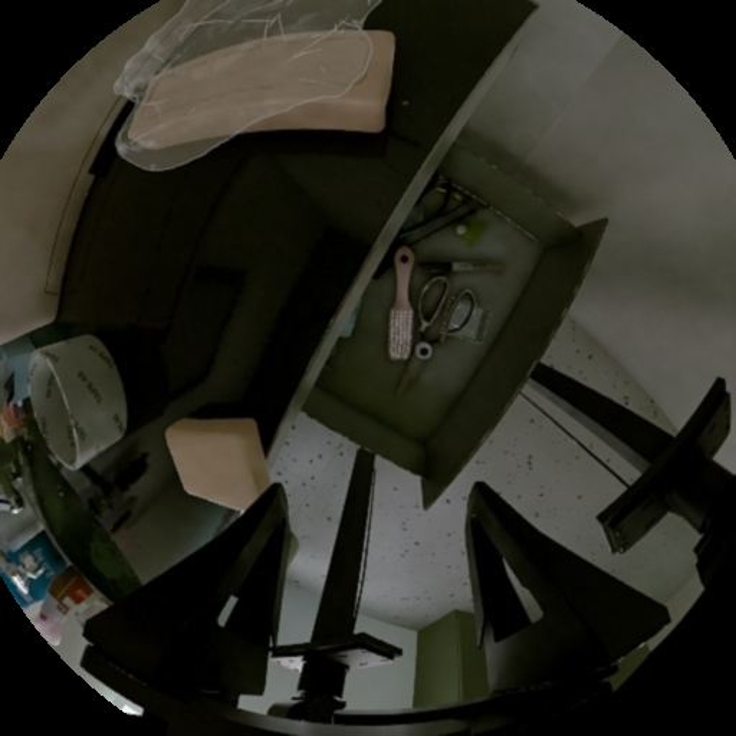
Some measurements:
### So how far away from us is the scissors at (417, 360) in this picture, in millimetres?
408 millimetres from the camera.

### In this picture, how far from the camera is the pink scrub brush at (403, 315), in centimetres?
I'd say 39.6 centimetres.

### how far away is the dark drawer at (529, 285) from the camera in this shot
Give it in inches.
14.4 inches from the camera.

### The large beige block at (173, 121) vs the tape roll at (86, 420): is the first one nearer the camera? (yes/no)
yes

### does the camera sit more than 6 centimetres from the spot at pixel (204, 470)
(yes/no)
yes

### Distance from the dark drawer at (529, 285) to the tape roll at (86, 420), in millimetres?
Approximately 491 millimetres.

